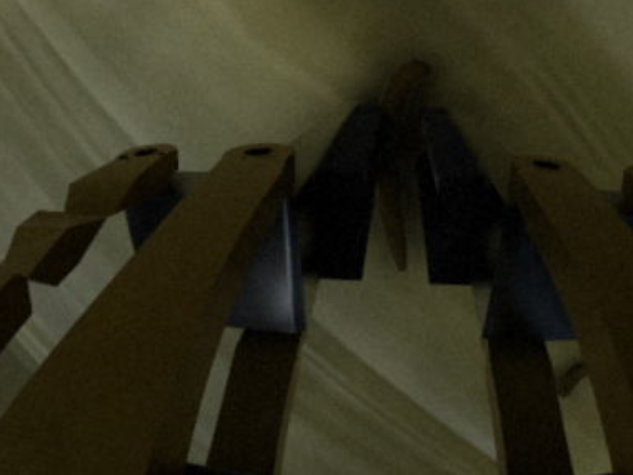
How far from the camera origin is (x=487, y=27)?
117 mm

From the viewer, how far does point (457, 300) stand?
0.485ft

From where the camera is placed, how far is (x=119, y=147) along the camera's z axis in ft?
0.51

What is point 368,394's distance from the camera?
168 mm

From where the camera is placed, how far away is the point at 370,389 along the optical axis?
16.7 cm

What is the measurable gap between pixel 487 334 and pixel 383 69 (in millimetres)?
98

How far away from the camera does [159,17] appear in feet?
0.45

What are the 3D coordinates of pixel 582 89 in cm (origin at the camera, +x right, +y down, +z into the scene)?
(8.8, -5.1, 11.6)

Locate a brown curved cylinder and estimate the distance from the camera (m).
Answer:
[397,97], 0.120 m

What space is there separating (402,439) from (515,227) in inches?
6.12

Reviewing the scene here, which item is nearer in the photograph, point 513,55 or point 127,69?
point 513,55

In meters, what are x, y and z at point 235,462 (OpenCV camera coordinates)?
(-0.010, 0.026, 0.044)

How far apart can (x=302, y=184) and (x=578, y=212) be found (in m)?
0.04

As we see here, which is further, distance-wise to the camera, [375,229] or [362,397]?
[362,397]

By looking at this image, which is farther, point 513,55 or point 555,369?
point 555,369

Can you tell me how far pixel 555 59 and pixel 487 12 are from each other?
2.8cm

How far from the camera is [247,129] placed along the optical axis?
0.468 ft

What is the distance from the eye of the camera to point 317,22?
0.416ft
